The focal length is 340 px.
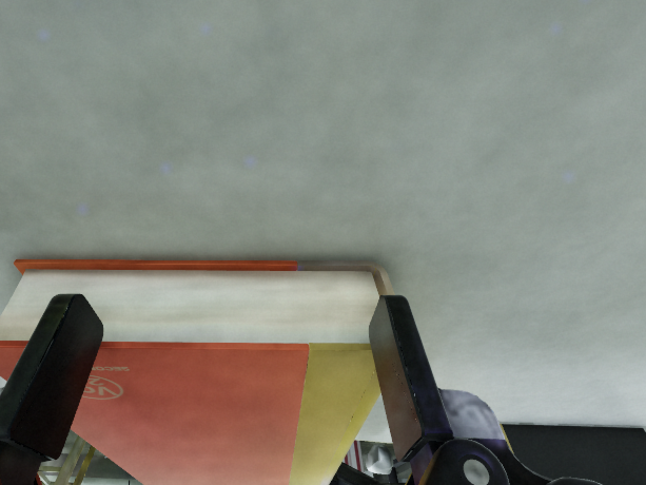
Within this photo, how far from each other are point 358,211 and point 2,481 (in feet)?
0.403

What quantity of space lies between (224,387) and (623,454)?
355mm

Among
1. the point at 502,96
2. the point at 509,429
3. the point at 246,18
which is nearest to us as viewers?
the point at 246,18

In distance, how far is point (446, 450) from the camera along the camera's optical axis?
0.236 ft

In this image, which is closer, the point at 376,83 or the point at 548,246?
the point at 376,83

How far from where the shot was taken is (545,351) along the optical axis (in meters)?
0.229

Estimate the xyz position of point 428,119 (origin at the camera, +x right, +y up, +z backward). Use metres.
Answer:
(0.030, 0.037, -0.111)

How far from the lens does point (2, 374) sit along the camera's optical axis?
11.8 centimetres

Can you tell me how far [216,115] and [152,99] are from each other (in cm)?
1.9

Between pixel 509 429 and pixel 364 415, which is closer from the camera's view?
pixel 364 415

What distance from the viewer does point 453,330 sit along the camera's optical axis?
203 millimetres

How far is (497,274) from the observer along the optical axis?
17.0 centimetres

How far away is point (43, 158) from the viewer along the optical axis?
0.101 metres

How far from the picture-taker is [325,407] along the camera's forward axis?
161mm

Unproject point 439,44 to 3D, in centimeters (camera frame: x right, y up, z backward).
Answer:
(2.9, 5.1, -9.6)

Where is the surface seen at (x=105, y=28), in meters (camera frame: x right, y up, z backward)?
(-0.056, 0.054, -0.080)

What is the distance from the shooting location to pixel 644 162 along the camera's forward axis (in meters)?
0.132

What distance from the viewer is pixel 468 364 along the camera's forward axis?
235mm

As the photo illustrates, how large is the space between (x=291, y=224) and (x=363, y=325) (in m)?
0.047

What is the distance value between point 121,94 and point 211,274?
3.03 inches

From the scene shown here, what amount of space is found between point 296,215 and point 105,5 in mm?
84

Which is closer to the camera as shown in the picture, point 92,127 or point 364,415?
point 92,127

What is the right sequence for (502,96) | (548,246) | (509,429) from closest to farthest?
(502,96) → (548,246) → (509,429)
